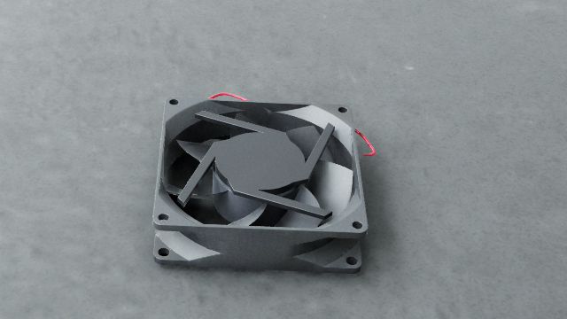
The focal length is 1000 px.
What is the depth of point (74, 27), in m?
0.585
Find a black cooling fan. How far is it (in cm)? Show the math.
Pixel: (269, 201)
Edge pixels: (156, 175), (363, 194)
Size in pixels = √((363 - 156)² + (194 - 175)²) = 208 px
True size ≈ 9.7 cm
Distance from the camera = focal length · true size / size in pixels = 1000 · 9.7 / 208 = 46.6 cm
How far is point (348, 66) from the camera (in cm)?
57.2
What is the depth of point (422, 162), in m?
0.507
